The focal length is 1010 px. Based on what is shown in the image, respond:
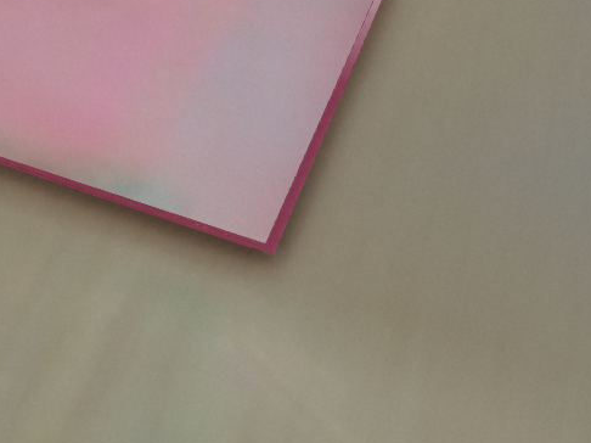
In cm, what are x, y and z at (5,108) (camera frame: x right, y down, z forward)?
(-14.5, -5.6, 49.5)

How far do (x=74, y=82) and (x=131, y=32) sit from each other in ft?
0.15

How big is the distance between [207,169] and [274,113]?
51 millimetres

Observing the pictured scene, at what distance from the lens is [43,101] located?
1.642ft

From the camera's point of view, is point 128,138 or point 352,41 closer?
point 128,138

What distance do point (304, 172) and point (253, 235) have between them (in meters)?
0.05

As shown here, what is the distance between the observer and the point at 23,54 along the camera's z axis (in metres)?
0.52

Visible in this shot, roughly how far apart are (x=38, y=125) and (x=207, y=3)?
12.7 centimetres

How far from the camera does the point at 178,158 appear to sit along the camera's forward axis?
489 mm

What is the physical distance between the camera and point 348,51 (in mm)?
547

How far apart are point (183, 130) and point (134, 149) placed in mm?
27

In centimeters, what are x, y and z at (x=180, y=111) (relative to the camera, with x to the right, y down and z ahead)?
(-5.8, -5.6, 50.7)

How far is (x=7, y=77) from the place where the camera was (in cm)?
50.7

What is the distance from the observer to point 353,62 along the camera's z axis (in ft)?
1.80

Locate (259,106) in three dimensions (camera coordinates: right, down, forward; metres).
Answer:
(-0.018, -0.059, 0.516)

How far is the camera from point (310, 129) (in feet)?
1.67

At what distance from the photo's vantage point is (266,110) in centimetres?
51.5

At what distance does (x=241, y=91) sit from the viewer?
1.707 feet

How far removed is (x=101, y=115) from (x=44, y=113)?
2.8cm

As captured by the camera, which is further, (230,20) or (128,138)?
(230,20)
